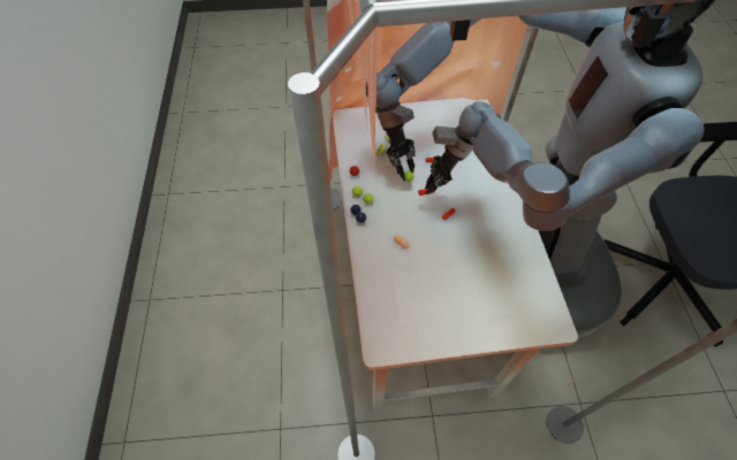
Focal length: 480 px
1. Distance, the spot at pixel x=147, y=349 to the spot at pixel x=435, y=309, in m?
Roughly 1.36 m.
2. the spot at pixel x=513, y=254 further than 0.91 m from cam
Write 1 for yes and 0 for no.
1
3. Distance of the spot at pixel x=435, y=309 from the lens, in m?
1.36 m, roughly.
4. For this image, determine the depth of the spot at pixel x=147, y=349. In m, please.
2.06 m, roughly.
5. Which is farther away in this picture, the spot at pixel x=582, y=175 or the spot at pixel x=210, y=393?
The spot at pixel x=210, y=393 is the more distant one.
